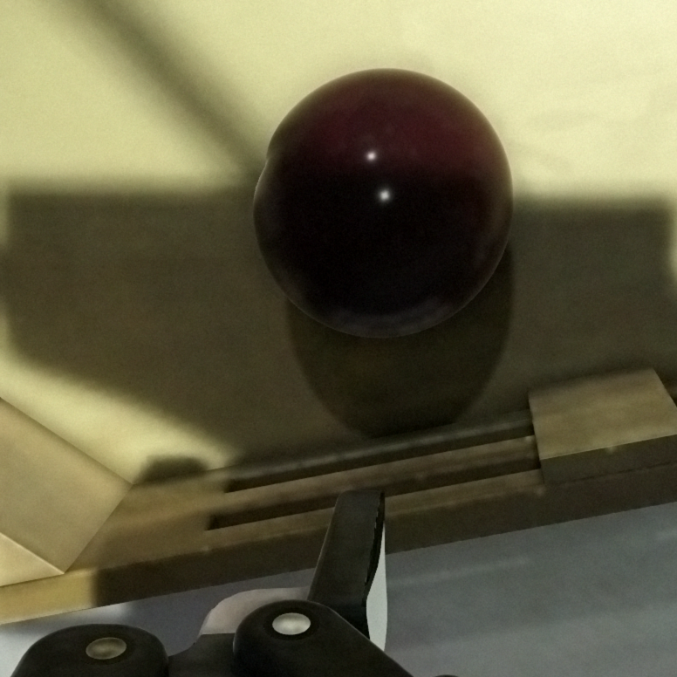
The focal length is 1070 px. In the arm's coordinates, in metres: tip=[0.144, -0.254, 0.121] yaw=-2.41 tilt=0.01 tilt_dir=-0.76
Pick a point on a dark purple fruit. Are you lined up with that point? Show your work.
Dark purple fruit: at (391, 161)
Spot straight below the gripper: (585, 371)
Gap right in the image ~ -0.043 m
Gap up in the image ~ 0.052 m
Image right, in the arm's axes = (cos(yaw), sin(yaw)) = (cos(-2.41), sin(-2.41)) = (-0.744, -0.668)
Image up, in the arm's axes = (-sin(yaw), cos(yaw)) = (0.668, -0.744)
Move = gap right * image right + gap up * image up = -0.043 * (-0.744, -0.668) + 0.052 * (0.668, -0.744) = (0.067, -0.010) m
Goal = tip + move = (0.144, -0.254) + (0.067, -0.010) = (0.211, -0.264) m
Length of the move = sqrt(0.067**2 + (-0.010)**2) = 0.068 m
Lined up (within 0.02 m)? 0.068 >= 0.02, so no
